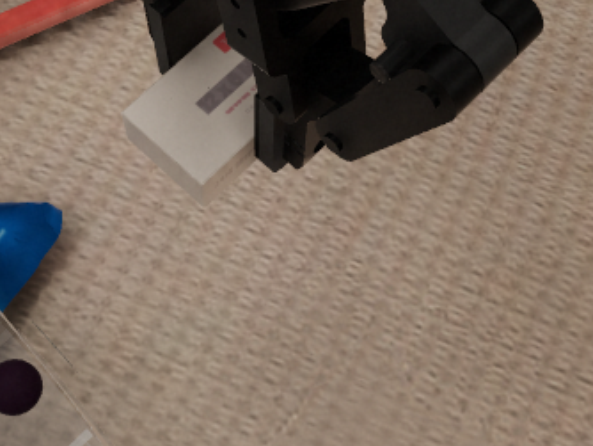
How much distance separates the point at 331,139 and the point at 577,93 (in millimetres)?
274

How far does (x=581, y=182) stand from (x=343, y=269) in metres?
0.109

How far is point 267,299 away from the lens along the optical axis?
1.442ft

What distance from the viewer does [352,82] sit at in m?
0.236

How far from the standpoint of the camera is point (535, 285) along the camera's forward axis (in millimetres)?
443

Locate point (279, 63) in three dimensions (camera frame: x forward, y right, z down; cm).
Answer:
(22.3, -0.4, -3.3)

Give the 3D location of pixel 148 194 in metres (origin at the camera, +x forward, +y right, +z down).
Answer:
(0.458, -0.064, -0.012)

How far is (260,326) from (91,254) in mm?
78

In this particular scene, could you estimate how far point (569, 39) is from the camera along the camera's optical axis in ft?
1.600

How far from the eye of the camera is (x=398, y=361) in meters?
0.429

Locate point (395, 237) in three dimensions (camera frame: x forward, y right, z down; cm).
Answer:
(45.1, 4.1, 0.6)

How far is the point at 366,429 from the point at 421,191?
0.106 meters

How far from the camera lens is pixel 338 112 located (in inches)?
8.79

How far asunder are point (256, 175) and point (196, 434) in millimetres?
115

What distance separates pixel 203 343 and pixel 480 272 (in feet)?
0.387

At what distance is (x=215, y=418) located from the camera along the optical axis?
42.0 centimetres

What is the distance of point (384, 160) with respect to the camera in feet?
1.525

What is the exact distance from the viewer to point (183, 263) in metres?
0.445
